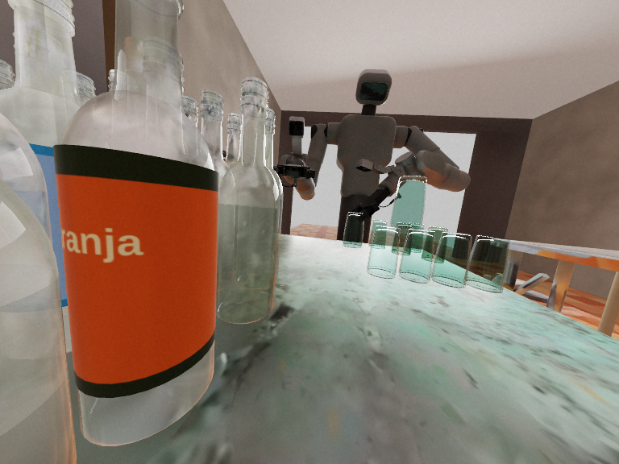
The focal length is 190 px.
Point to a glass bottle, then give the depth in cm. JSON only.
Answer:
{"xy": [109, 155], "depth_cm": 8.0}

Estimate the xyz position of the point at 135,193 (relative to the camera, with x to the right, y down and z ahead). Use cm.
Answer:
(-7.9, -1.7, 8.5)

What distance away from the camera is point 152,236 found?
0.091 metres

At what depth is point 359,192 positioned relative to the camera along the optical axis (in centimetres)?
91.8

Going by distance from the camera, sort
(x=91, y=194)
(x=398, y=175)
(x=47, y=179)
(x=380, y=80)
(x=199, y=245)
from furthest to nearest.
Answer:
(x=380, y=80)
(x=398, y=175)
(x=47, y=179)
(x=199, y=245)
(x=91, y=194)

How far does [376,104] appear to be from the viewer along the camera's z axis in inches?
34.52

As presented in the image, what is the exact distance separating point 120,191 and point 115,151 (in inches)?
0.65

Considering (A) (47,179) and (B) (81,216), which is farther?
(A) (47,179)

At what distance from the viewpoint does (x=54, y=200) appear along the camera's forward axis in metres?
0.138

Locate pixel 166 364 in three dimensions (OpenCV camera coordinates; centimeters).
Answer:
(-7.9, 7.3, 10.4)

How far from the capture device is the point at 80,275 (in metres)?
0.086

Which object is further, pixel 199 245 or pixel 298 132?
pixel 298 132

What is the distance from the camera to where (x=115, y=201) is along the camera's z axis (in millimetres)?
83

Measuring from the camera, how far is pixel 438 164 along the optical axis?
0.623 metres

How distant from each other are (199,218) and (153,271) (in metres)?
0.034

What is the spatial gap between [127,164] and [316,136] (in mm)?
967

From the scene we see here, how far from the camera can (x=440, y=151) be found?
0.820m

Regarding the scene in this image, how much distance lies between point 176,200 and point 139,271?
1.52 inches
